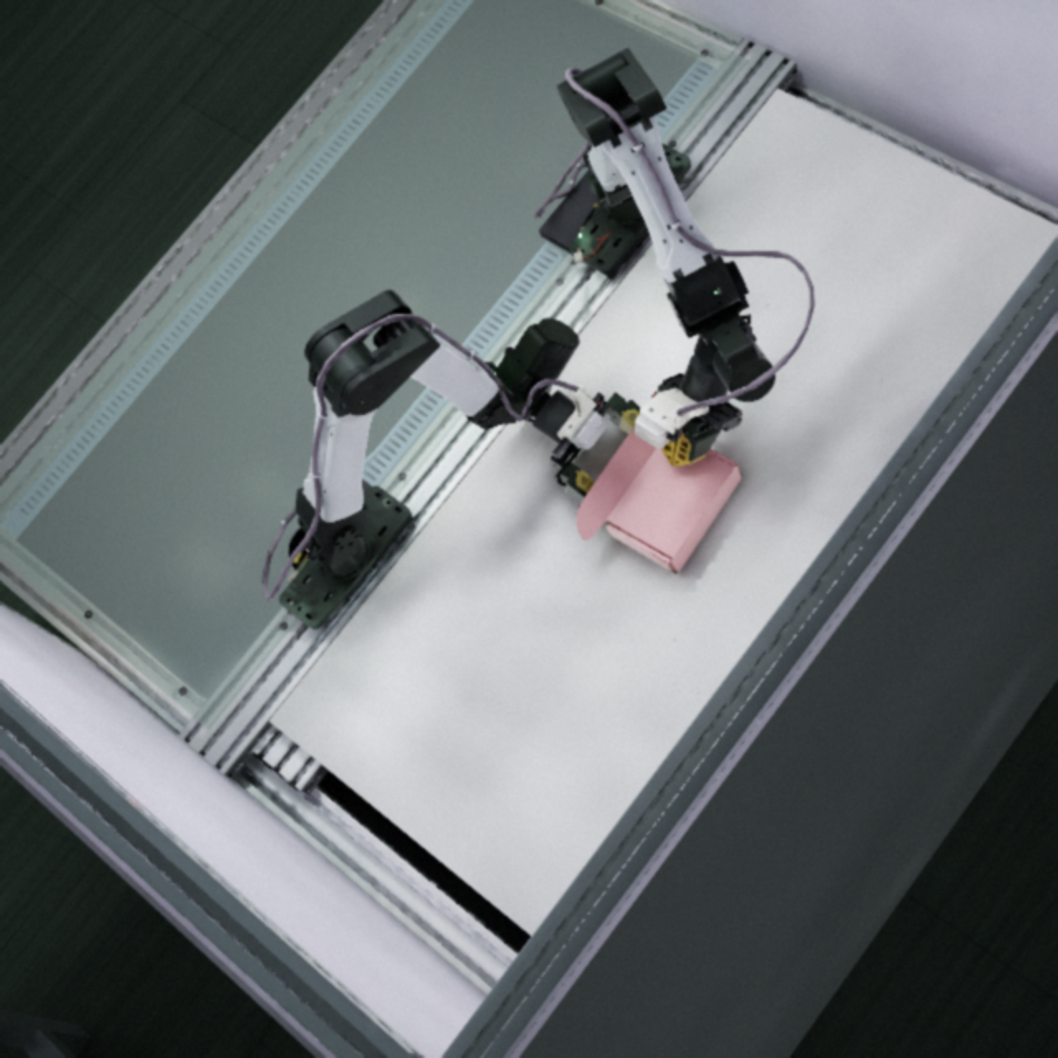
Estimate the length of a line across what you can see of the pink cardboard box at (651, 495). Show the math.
Real size ≈ 14.8 cm
Opposite edges: (606, 465), (705, 531)
Apparent size = √((705 − 606)² + (531 − 465)²) = 119 px
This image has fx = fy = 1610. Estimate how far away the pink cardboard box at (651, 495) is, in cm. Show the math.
Depth = focal length × real size ÷ apparent size = 1610 × 14.8 ÷ 119 = 200.2 cm
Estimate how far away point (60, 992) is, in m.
2.828
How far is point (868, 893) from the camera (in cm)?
163.8
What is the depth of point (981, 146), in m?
2.108
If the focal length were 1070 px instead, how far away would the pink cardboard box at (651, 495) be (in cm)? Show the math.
Depth = focal length × real size ÷ apparent size = 1070 × 14.8 ÷ 119 = 133.1 cm
